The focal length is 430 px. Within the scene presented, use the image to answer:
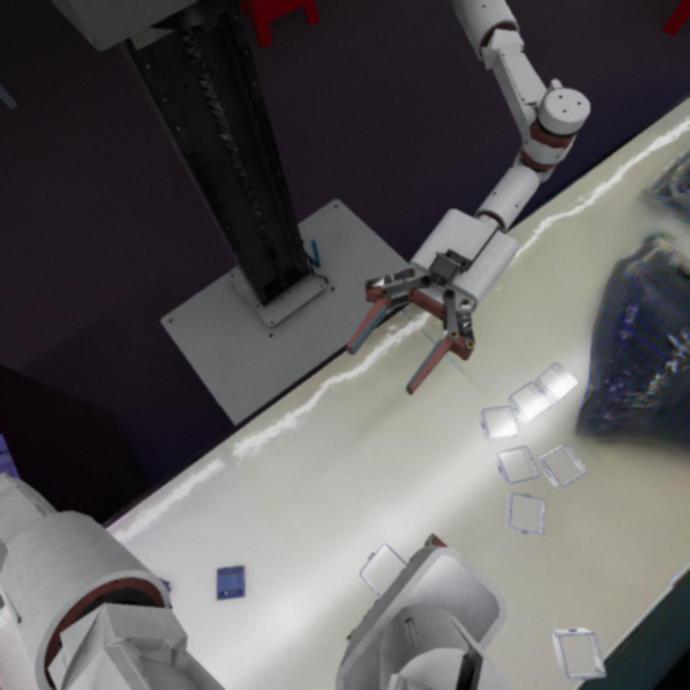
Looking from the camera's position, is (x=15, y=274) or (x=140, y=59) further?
(x=15, y=274)

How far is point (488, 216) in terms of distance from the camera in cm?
47.3

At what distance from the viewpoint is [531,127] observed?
474 mm

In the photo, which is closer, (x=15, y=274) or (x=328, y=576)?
(x=328, y=576)

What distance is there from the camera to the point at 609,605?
445mm

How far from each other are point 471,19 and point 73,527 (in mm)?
660

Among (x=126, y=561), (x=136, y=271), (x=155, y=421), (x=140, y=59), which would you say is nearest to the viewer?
(x=126, y=561)

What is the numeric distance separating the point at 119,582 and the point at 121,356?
143.2cm

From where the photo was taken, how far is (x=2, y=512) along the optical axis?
0.881 feet

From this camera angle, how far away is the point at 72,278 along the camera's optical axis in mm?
1602

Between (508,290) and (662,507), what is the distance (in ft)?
1.020

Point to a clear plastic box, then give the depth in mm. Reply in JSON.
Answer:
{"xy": [585, 655], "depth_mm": 414}

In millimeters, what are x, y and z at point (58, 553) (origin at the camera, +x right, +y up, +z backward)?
(-137, -100, -205)

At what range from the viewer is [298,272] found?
1001mm

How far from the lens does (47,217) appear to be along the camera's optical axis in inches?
68.11

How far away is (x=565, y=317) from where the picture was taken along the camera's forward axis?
57.7 centimetres

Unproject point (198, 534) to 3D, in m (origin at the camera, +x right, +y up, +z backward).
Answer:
(-0.171, -0.222, -0.502)

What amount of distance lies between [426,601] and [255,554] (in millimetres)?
334
